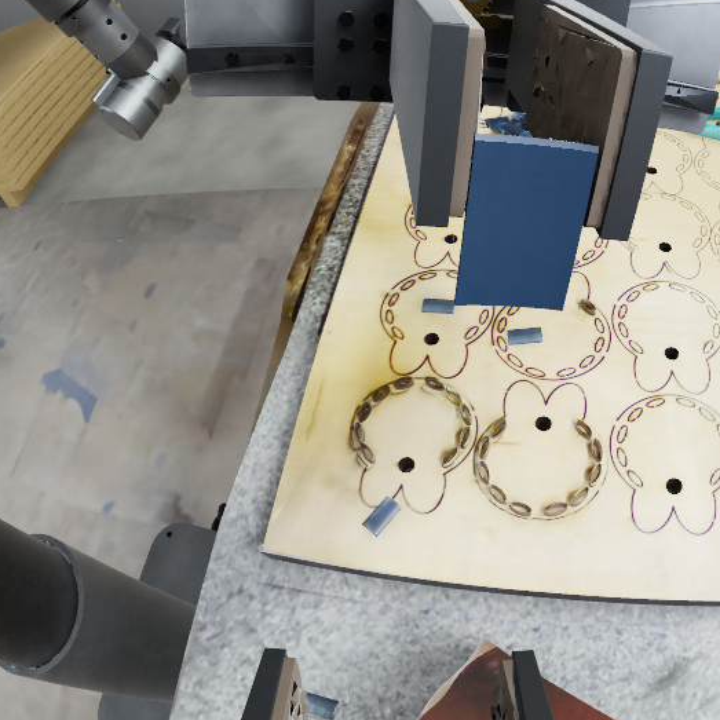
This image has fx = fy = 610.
Should the hand be moved left or right to match up with the point at (483, 587)? Answer: From what I can see, right.
teleop check: sideways distance from claw to the point at (358, 653)? Answer: 2.9 cm to the left to line up with the point at (358, 653).
Give me the side offset to the point at (694, 219), measured from the fingertips. Answer: Just about 23.2 cm to the right.
What vertical offset, in the gripper frame, lies between the point at (694, 219) and the gripper's approach axis? Answer: Offset is 4.5 cm up.
Distance the end effector must still advance to come level with the point at (483, 587)? Answer: Something like 18.2 cm.
Forward distance along the gripper's pointing direction, fingertips to the point at (694, 219)? Answer: 38.0 cm ahead.
